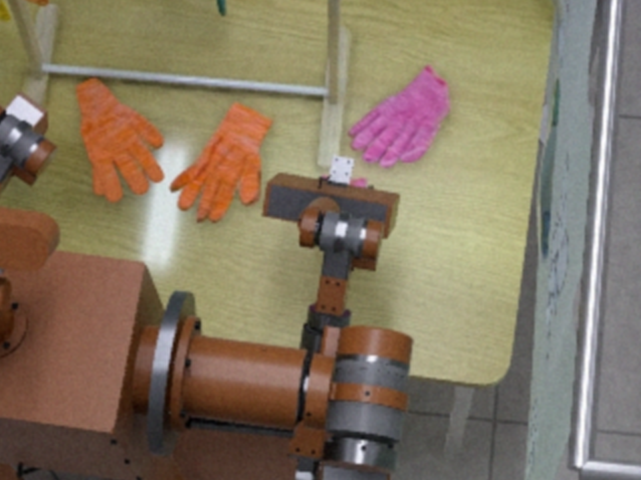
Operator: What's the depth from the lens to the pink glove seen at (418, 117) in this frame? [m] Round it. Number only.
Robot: 2.5
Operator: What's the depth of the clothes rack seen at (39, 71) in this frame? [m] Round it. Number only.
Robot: 2.6
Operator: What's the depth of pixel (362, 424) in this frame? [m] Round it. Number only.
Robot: 1.7
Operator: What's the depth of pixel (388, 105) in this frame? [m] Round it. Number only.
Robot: 2.5
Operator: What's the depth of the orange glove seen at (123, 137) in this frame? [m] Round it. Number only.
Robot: 2.5
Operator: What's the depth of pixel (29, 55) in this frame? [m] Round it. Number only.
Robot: 2.5
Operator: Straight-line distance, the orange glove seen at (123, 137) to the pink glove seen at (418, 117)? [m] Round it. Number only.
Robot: 0.4
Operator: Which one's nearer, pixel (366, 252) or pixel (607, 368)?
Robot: pixel (366, 252)
